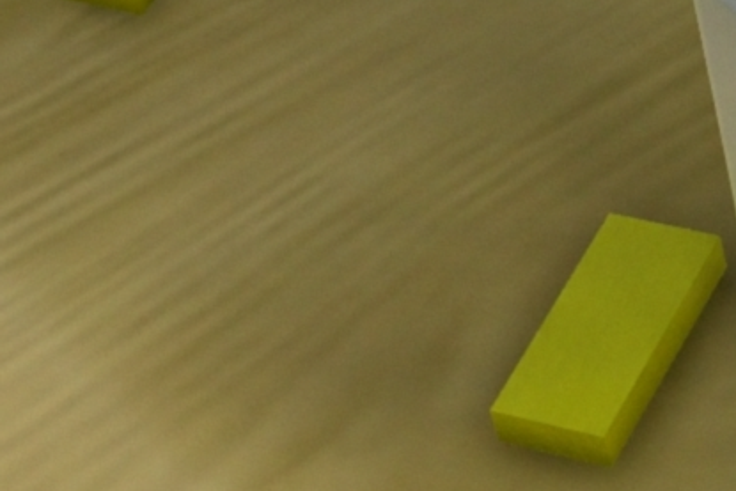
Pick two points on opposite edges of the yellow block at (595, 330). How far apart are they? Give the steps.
Physical span ≈ 2.1 cm
Endpoints: (553, 306), (666, 371)
Span in the image = √((666 - 553)² + (371 - 306)²) = 130 px
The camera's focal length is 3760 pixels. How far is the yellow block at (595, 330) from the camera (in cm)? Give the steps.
Distance = focal length × physical span / span in the image = 3760 × 2.1 / 130 = 60.7 cm
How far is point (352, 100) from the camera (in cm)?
65.4
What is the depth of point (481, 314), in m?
0.613
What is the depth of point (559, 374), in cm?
59.1
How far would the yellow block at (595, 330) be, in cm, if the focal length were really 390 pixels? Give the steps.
Distance = focal length × physical span / span in the image = 390 × 2.1 / 130 = 6.3 cm
